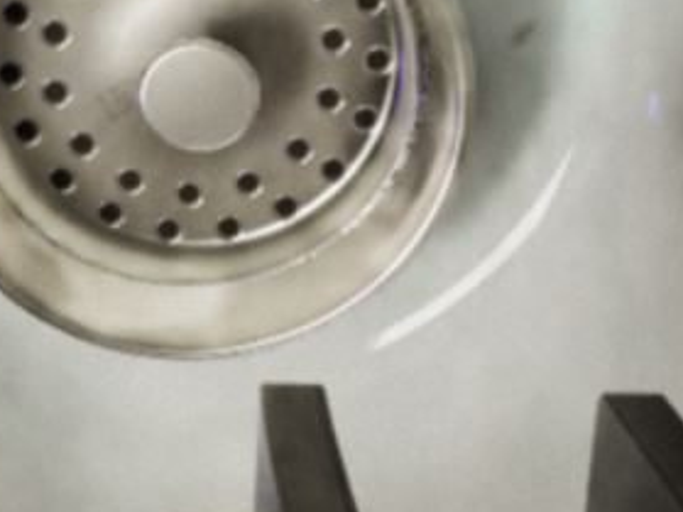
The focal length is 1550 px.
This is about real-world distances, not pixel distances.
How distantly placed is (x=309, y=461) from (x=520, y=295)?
125mm

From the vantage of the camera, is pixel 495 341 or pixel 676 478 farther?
pixel 495 341

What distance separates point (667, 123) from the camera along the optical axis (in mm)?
245

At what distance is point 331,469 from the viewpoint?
0.474 ft

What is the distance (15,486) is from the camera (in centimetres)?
25.9

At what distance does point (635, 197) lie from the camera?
252 mm

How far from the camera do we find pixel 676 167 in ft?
0.802

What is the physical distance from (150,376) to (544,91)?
8.4 cm

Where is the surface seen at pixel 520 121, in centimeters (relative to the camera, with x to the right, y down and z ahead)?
(2.9, -2.2, 25.8)

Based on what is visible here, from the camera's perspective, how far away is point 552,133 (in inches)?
10.17

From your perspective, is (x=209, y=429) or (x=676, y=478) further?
(x=209, y=429)

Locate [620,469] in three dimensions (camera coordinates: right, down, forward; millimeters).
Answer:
(28, 22, 162)

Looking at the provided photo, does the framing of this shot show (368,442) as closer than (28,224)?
No

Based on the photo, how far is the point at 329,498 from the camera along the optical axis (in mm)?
138

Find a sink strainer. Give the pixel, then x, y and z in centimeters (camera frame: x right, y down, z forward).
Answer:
[248,121], at (-1.4, -2.0, 23.4)

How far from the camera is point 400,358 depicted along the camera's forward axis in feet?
0.896

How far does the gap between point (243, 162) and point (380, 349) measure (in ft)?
0.146

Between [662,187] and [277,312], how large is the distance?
0.206 feet
